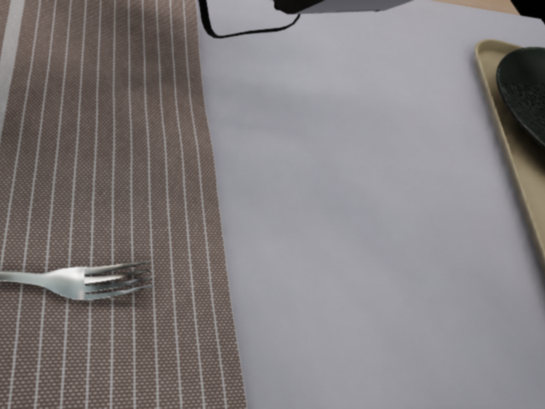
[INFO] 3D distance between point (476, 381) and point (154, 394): 216 mm
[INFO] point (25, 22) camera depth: 439 mm
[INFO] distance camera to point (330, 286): 373 mm
